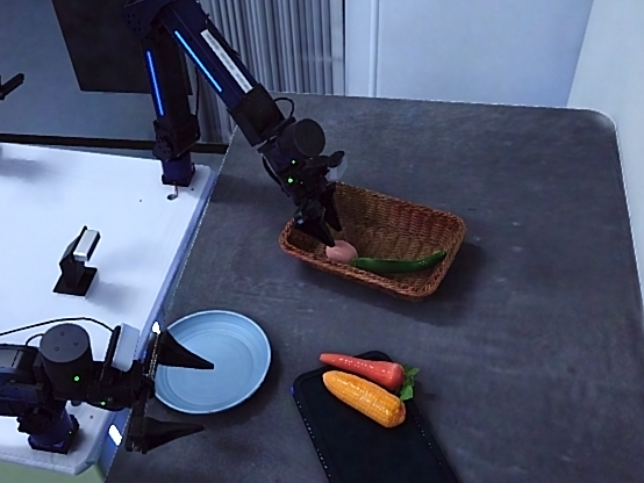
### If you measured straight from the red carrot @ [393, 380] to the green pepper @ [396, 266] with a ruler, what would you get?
0.23m

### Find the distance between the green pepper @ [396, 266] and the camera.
1.29m

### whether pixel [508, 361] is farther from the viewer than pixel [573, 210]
No

